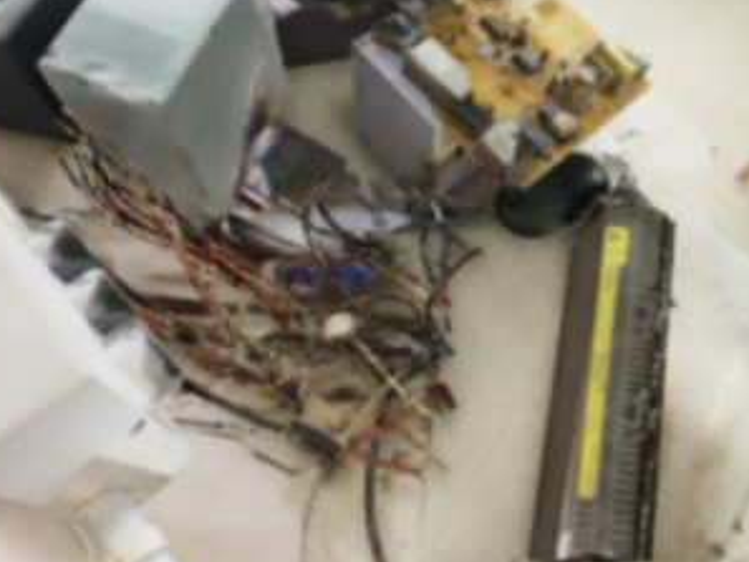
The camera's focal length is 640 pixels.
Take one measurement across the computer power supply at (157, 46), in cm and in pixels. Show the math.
True size: about 17.2 cm
Opposite edges: (84, 0), (277, 121)
Size in pixels = sqrt((277 - 84)^2 + (121 - 0)^2) = 228 px
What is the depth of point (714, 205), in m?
1.56
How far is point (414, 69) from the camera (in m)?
0.45
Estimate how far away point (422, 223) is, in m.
0.53
